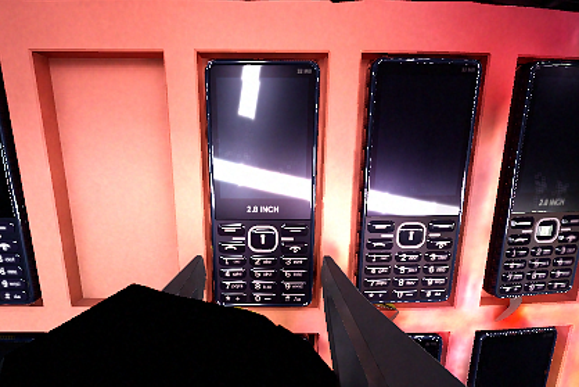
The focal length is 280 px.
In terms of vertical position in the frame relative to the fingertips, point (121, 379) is further down.
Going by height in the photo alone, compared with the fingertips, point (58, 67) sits higher.
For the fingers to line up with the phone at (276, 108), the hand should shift 0.6 cm right.
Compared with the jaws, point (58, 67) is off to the left.
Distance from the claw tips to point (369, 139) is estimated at 8.0 cm.
